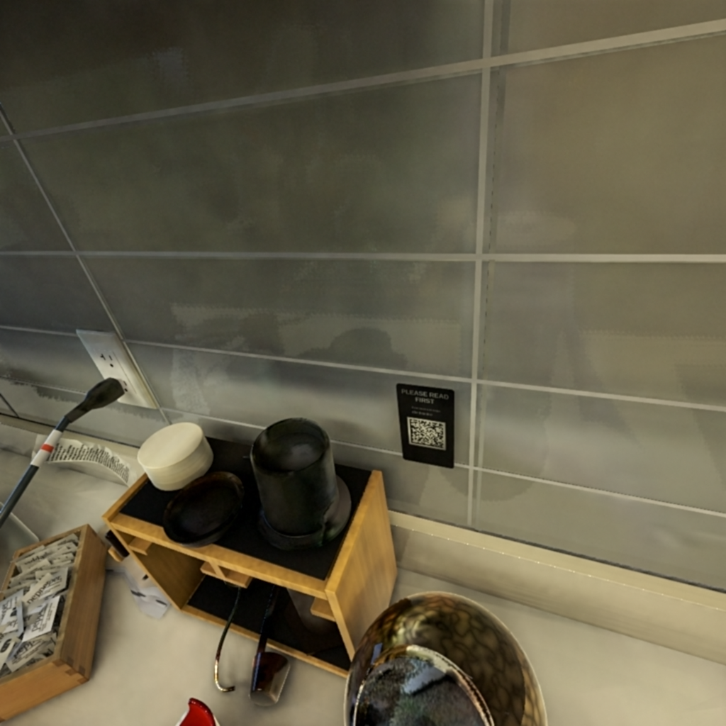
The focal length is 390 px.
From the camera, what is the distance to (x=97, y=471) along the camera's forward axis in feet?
2.27

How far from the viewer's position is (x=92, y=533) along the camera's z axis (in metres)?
0.55

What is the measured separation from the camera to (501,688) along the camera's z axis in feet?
0.91

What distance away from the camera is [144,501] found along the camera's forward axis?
398mm

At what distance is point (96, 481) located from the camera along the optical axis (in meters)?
0.70

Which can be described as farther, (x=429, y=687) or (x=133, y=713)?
(x=133, y=713)

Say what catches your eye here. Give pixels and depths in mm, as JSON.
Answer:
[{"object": "dark shallow oval dish", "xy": [196, 518], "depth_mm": 369}, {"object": "short white cylinder", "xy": [179, 449], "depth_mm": 403}, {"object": "black container", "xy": [286, 503], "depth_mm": 314}, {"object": "black qr code sign", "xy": [434, 432], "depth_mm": 366}]

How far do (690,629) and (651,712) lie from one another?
0.278 ft

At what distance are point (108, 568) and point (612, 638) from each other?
635mm

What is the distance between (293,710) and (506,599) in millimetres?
257

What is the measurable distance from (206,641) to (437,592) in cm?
30.2

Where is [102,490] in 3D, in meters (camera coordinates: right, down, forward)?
(-0.451, 0.221, 0.683)

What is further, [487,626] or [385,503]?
[385,503]

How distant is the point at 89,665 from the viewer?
1.491 feet

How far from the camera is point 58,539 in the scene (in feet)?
1.76

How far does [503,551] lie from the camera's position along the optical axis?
41.5cm

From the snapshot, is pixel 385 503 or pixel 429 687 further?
pixel 385 503

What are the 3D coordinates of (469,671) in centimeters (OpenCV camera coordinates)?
(7.6, 21.8, 28.0)
